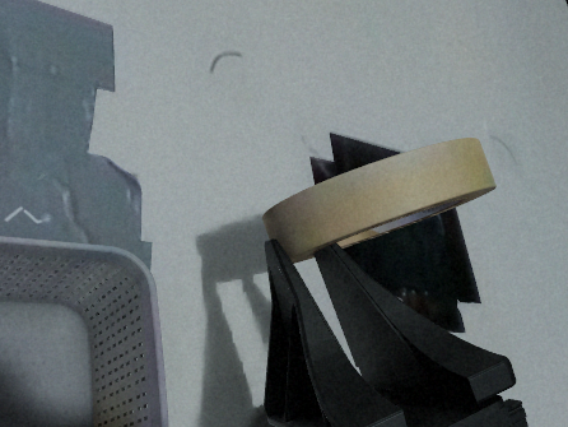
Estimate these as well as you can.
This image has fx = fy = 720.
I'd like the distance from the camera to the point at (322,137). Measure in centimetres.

52.2

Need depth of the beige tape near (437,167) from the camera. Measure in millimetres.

295

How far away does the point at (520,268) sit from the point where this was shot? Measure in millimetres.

593

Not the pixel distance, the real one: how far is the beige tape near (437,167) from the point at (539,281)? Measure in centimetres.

35.3

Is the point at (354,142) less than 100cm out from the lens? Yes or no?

yes

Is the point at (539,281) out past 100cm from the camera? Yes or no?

no

